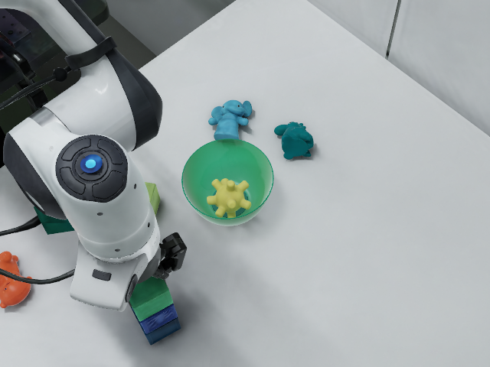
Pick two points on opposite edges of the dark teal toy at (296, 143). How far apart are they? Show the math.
Real size ≈ 6.3 cm
Edges: (289, 123), (301, 155)
Size in the image = sqrt((301 - 289)^2 + (155 - 123)^2) = 34 px
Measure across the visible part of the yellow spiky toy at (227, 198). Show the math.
Real size ≈ 6.3 cm
Edges: (206, 198), (244, 198)
Size in the image = 244 - 206 = 38 px
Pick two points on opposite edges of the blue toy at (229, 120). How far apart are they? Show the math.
Real size ≈ 7.0 cm
Edges: (209, 120), (247, 120)
Size in the image = 247 - 209 = 38 px
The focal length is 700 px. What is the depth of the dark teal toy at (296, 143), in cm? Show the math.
Distance from the camera = focal length * real size / size in the image = 700 * 6.3 / 34 = 129.7 cm
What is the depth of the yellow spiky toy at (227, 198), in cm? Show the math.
Distance from the camera = focal length * real size / size in the image = 700 * 6.3 / 38 = 116.1 cm
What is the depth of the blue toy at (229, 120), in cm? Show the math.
Distance from the camera = focal length * real size / size in the image = 700 * 7.0 / 38 = 128.9 cm
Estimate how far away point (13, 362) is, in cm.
107.0
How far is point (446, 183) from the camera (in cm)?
120.5
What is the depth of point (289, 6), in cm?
141.6
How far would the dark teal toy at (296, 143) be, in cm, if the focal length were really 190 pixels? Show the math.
Distance from the camera = focal length * real size / size in the image = 190 * 6.3 / 34 = 35.2 cm
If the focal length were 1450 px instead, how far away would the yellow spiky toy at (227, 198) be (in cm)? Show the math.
Distance from the camera = focal length * real size / size in the image = 1450 * 6.3 / 38 = 240.4 cm
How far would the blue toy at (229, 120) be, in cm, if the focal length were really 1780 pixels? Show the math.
Distance from the camera = focal length * real size / size in the image = 1780 * 7.0 / 38 = 327.9 cm
